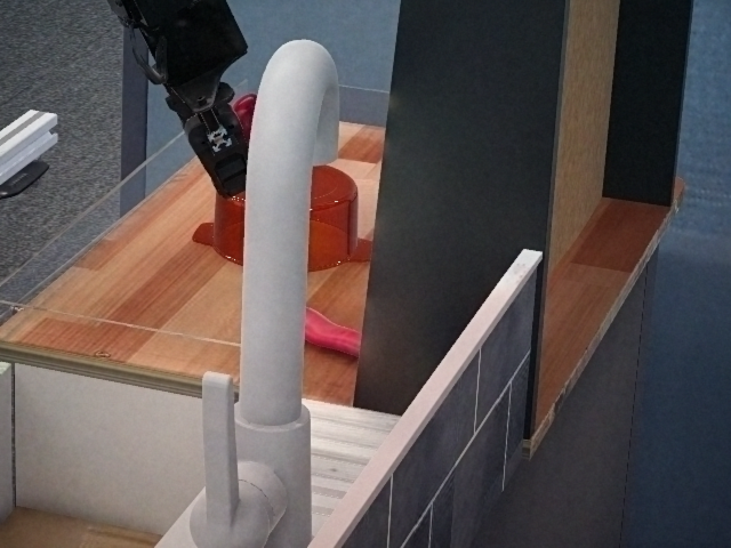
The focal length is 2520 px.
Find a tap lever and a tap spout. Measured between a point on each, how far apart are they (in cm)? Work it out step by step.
Tap lever: at (246, 508), depth ≈ 103.0 cm
Tap spout: at (273, 220), depth ≈ 102.1 cm
Difference in the image plane ≈ 11.8 cm
Depth difference = 103.0 − 102.1 = 0.9 cm
Total distance = √(difference in the image plane² + depth difference²) = √(11.8² + 0.9²) = 11.8 cm
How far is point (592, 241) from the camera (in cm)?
145.3
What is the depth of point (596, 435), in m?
1.45
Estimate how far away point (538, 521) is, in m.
1.32
